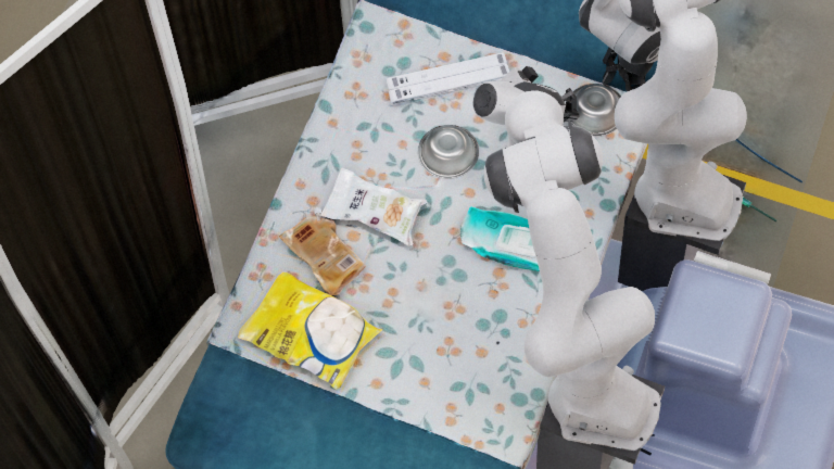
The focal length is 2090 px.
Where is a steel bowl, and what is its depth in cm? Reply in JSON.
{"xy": [447, 147], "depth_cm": 445.7}
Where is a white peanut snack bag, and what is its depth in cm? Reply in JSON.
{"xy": [376, 210], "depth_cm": 439.9}
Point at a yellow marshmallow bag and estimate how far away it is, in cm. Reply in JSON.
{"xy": [291, 328], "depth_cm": 429.8}
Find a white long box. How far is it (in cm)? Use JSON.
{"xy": [447, 74], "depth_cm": 456.9}
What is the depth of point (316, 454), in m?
4.207
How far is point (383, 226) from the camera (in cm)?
439.2
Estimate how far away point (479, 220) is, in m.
4.400
